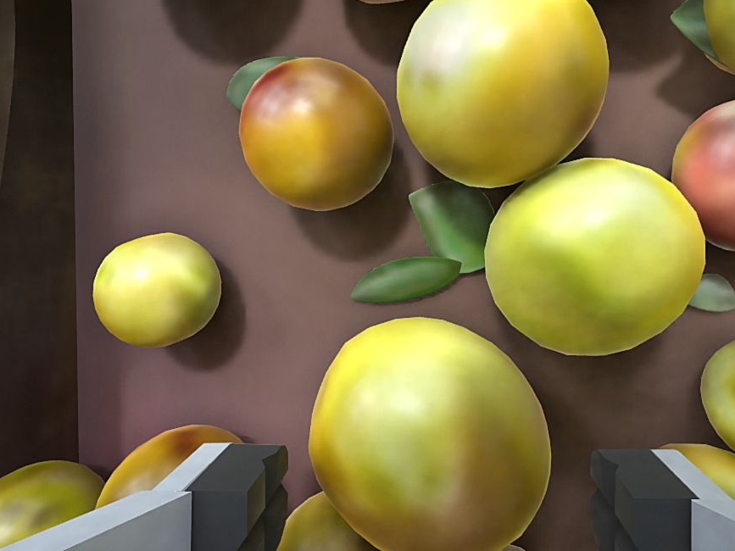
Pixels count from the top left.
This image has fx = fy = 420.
EE-frame vertical error the surface at [174, 218]: up 2 inches
offset from gripper axis to the surface at [381, 215]: left 1 inch / up 2 inches
the surface at [174, 218] horizontal side vs hand: left
